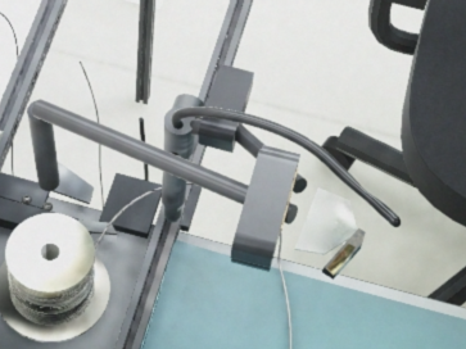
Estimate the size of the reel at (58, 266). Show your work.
Physical size ≈ 10.8 cm
Opposite edges: (35, 341), (74, 219)
Apparent size = sqrt((74 - 35)^2 + (341 - 219)^2) = 128 px
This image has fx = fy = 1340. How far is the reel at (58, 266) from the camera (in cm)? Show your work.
Depth = focal length * physical size / apparent size = 1340 * 10.8 / 128 = 113.1 cm
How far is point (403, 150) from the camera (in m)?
1.578
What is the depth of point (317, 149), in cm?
91.6
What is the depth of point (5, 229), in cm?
116.2
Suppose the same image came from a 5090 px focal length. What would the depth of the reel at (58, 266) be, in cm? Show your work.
Depth = focal length * physical size / apparent size = 5090 * 10.8 / 128 = 429.5 cm
